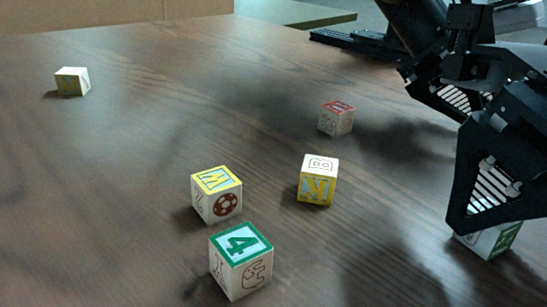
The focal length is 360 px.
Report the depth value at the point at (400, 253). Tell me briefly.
That's 26.3 centimeters.
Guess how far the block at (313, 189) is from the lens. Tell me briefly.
Depth: 30.0 centimeters.
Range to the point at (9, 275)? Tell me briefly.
It's roughly 22.6 centimeters from the lens.
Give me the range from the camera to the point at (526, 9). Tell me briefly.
I'd say 32.3 centimeters.
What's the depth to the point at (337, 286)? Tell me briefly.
23.4 centimeters from the camera.
